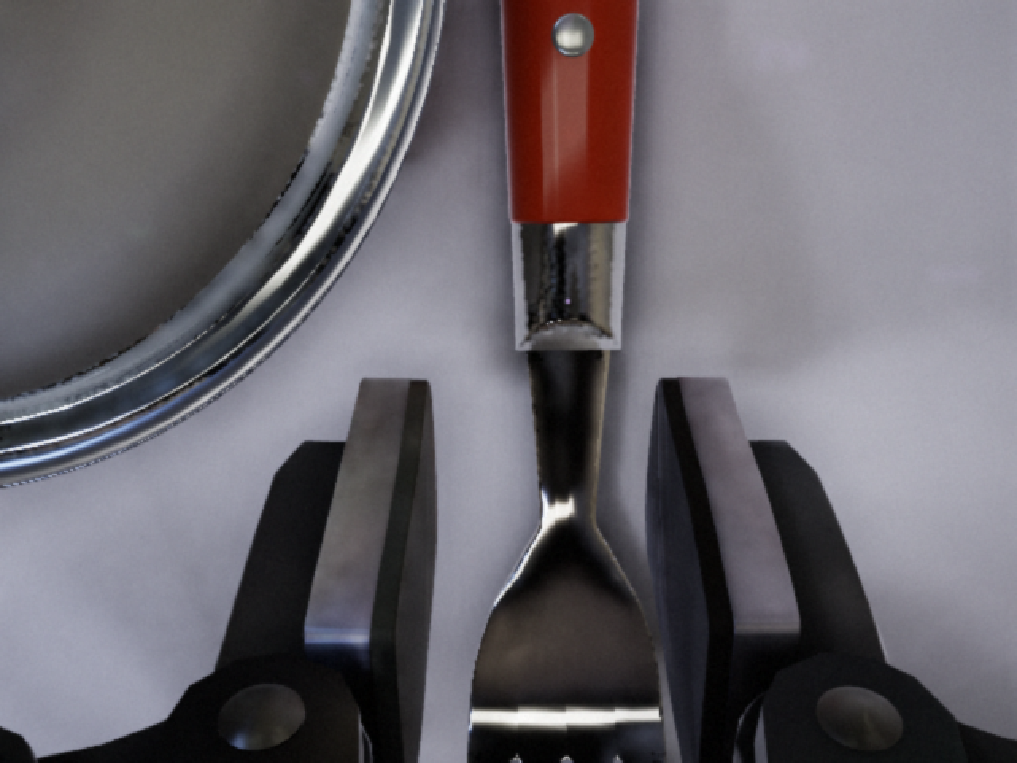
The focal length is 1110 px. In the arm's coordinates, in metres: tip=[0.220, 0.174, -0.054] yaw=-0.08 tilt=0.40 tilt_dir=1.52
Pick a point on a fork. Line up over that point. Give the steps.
Fork: at (566, 647)
Spot straight below the gripper: (540, 414)
Error right in the picture ≈ 0.003 m
Error up in the picture ≈ -0.031 m
Picture right, in the arm's axes = (cos(yaw), sin(yaw)) = (cos(-0.08), sin(-0.08)) = (0.997, -0.080)
Picture up, in the arm's axes = (-sin(yaw), cos(yaw)) = (0.080, 0.997)
Move = error right × picture right + error up × picture up = 0.003 × (0.997, -0.080) + (-0.031) × (0.080, 0.997) = (0.001, -0.031) m
New position = tip + move = (0.220, 0.174) + (0.001, -0.031) = (0.221, 0.143) m
Length of the move = √(0.001² + (-0.031)²) = 0.031 m
Lined up to begin with (within 0.02 m)? 0.031 ≥ 0.02, so no
